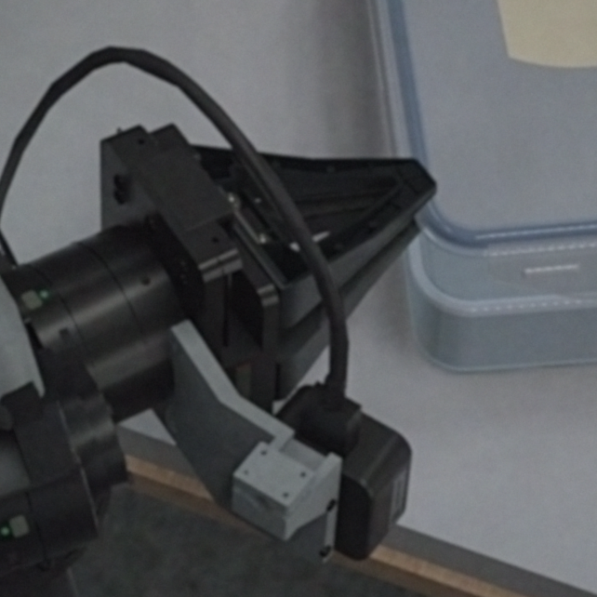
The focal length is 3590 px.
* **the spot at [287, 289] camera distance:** 109cm
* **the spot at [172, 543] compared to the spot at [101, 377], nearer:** the spot at [101, 377]
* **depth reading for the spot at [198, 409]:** 109cm
